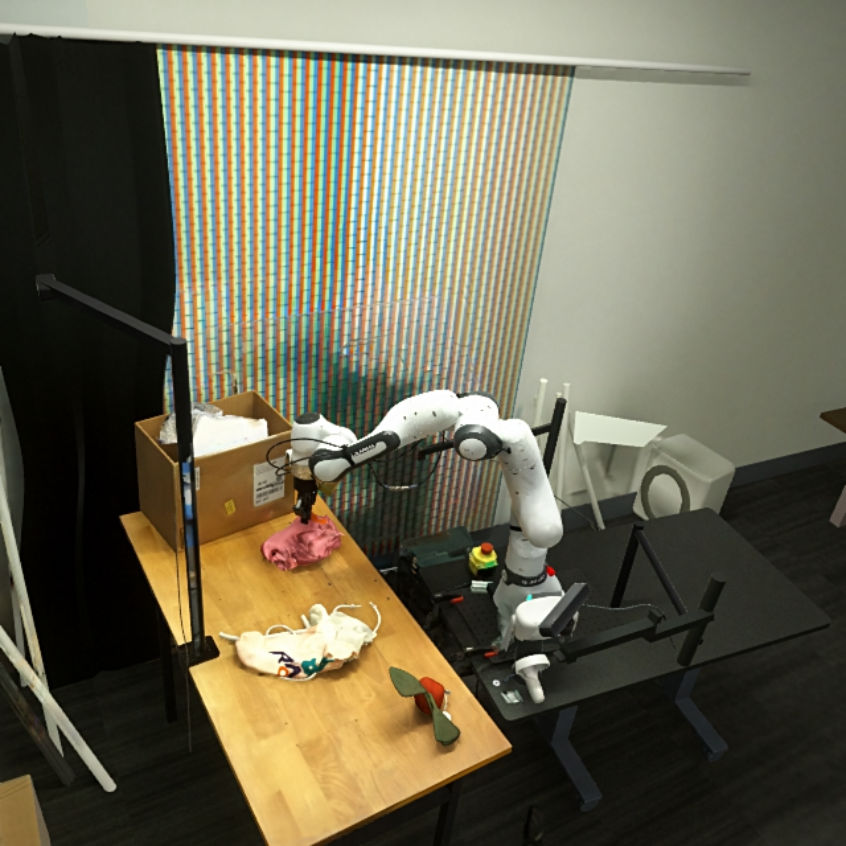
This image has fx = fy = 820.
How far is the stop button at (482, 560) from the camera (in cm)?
265.3
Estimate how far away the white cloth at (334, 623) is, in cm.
220.7
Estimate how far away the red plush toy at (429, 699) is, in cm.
185.3
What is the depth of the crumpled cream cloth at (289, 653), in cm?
201.8
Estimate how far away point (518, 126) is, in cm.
279.6
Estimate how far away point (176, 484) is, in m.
2.233
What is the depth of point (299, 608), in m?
2.224
